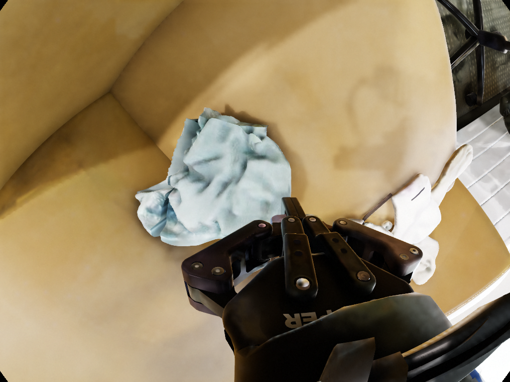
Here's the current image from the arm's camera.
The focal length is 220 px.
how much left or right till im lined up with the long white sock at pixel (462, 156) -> 36.5 centimeters right
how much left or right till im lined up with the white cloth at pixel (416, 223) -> 25.5 centimeters right
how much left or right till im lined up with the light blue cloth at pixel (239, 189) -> 4.2 centimeters left
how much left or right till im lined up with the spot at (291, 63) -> 1.2 centimeters right
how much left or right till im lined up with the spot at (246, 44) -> 3.4 centimeters left
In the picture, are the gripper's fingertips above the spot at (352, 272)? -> yes
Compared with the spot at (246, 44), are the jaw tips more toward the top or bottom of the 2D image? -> bottom
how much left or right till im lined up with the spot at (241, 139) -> 3.9 centimeters left
